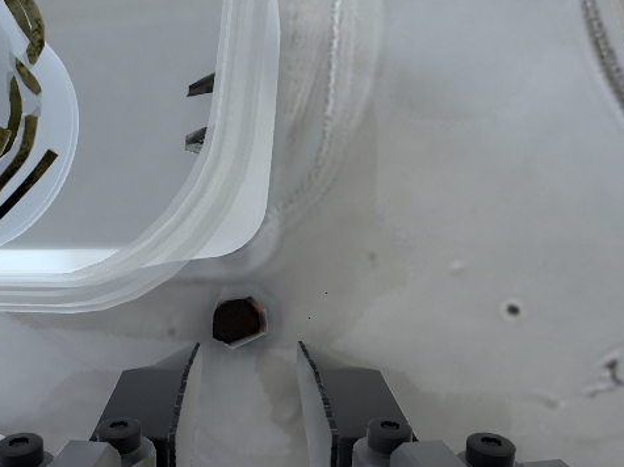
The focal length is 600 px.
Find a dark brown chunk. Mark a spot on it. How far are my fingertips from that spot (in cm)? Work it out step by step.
Where the fingertips would meet: pixel (249, 353), depth ≈ 15.3 cm
Dark brown chunk: pixel (250, 315), depth ≈ 17.1 cm
Ahead = object depth - fingertip depth = 17.1 - 15.3 = 1.8 cm
Right of the fingertips ≈ 0.0 cm
Down from the fingertips ≈ -0.8 cm
Distance = √(ahead² + right² + down²) = √(1.8² + 0.0² + (-0.8)²) = 2.0 cm
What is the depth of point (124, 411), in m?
0.101
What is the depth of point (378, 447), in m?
0.084
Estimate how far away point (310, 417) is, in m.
0.121
